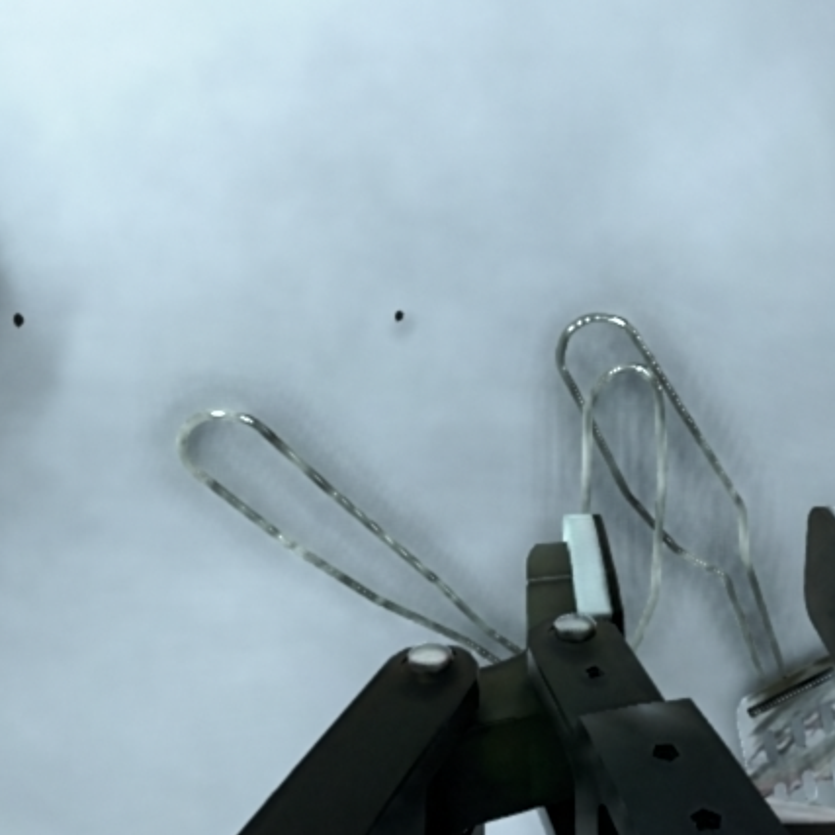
Q: How much farther forward along the tool axis is the small steel skimmer than the fingertips?
A: ~2.1 centimeters.
Q: For the point at (169, 32), give the up-or-down offset from the gripper's boresight in the wrist image.
A: Up by 9.0 centimeters.
Q: What is the projected distance from the fingertips to the point at (8, 411) along the approach direction?
A: ~0.6 centimeters.
Q: What's the end-effector-frame vertical offset between the gripper's line and the small steel skimmer?
A: Up by 2.8 centimeters.
Q: Is the small steel ladle further left than the gripper is? True or false?
A: True.
Q: Sideways and up-down adjustment to point the claw at the point at (313, 67)?
A: Left by 6.7 centimeters, then up by 8.4 centimeters.
Q: Where is the small steel ladle vertically relative to where my hand is pointing, in the wrist camera image?
A: Down by 1.2 centimeters.
